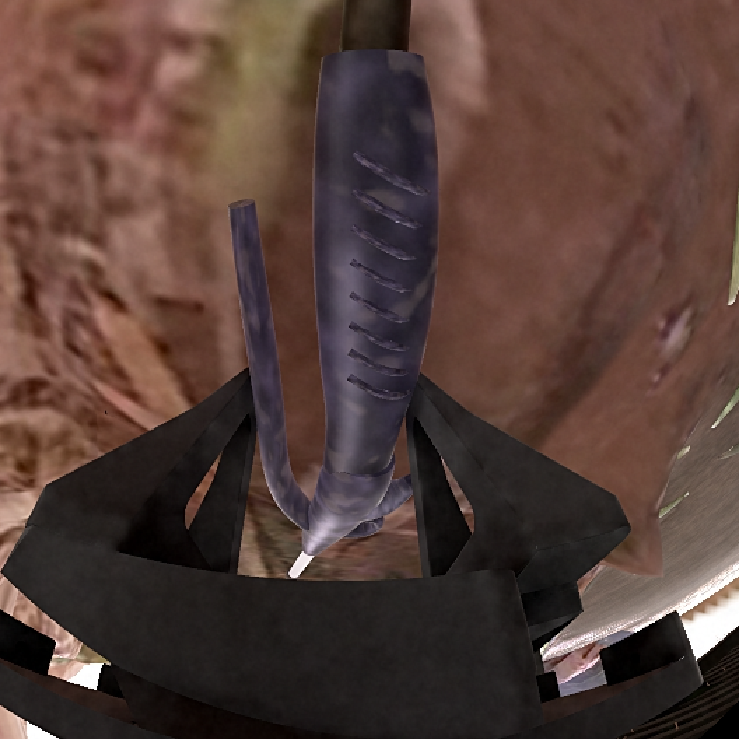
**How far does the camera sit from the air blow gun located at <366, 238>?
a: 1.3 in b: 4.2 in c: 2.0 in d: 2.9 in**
d

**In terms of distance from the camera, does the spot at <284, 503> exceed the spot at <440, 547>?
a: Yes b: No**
a

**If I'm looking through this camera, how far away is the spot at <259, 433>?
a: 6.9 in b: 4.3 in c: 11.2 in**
b

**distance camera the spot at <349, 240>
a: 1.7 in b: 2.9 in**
b

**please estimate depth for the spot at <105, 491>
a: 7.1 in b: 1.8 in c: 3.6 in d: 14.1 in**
b

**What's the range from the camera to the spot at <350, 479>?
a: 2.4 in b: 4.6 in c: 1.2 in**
b

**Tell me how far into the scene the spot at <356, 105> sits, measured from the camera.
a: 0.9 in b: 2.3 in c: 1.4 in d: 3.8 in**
b

